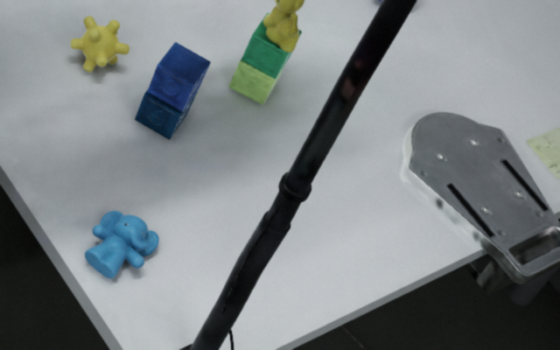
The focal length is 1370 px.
Q: Please tell me the depth of the blue block at (175, 80) as seen from the camera. Measure in m. Digits only.
A: 1.73
Q: What is the distance between the camera and the grey metal plate at (520, 232), in m? Digits only.
A: 1.87
Q: camera to the light green block at (263, 85) distance pls
Measure in m. Digits only.
A: 1.87
Q: What's the 3D distance the yellow spiky toy at (103, 45) to the blue block at (175, 80), in m? Digits only.
A: 0.13
Q: Estimate depth: the light blue toy at (107, 255). Measure in m. Digits only.
A: 1.63
